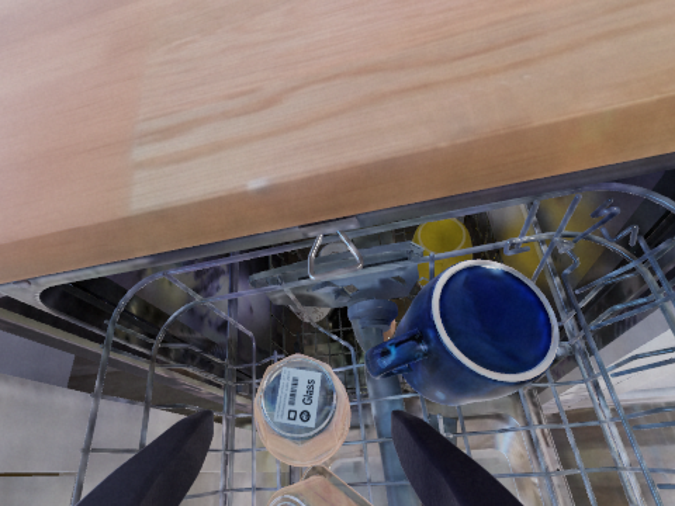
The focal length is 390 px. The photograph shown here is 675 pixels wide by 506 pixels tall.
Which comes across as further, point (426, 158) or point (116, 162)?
point (116, 162)

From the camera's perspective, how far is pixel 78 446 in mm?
309

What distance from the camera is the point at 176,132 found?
148 mm

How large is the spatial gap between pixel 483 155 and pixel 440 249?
54.2 centimetres

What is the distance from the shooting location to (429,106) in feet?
0.416

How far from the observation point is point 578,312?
28.0cm

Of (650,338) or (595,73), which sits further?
(650,338)

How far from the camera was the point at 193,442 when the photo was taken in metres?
0.146

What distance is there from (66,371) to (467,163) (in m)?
1.393

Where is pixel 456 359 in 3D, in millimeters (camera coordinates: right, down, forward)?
(72, 65, 248)

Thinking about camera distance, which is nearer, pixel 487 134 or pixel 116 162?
pixel 487 134

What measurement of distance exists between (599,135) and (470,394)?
19.4 cm

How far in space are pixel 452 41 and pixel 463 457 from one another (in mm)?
142

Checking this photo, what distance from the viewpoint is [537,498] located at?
0.595m

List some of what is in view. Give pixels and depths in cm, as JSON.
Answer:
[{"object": "dark blue mug", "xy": [453, 336], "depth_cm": 25.6}, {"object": "rack", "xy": [300, 347], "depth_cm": 73.7}, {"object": "clear glass", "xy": [308, 408], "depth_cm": 24.2}]

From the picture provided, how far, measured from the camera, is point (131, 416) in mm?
376

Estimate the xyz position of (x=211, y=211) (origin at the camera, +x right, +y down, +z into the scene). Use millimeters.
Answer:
(-45, -15, 135)

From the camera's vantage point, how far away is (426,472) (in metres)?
0.139
